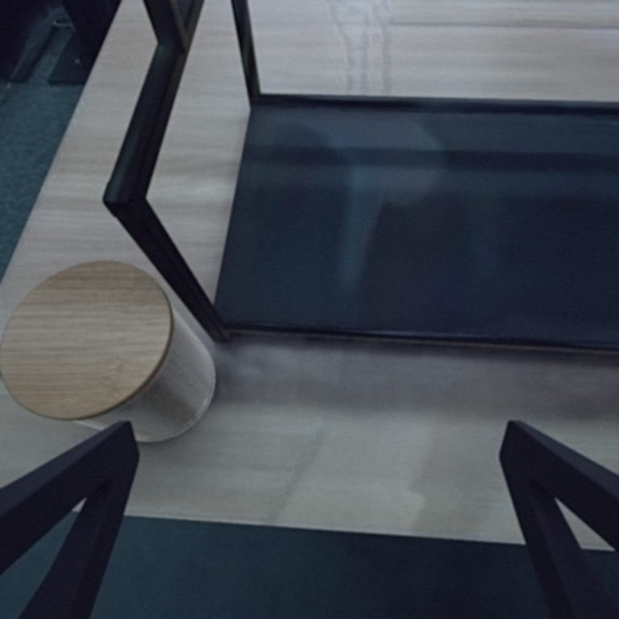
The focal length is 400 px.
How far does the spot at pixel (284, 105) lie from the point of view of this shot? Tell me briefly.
The z-distance from the camera to the spot at pixel (284, 105) is 31.8 centimetres.

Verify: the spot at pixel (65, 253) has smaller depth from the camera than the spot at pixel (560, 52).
Yes.

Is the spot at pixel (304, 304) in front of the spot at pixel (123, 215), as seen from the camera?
No.

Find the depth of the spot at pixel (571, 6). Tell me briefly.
In this image, the depth of the spot at pixel (571, 6) is roughly 38.1 centimetres.

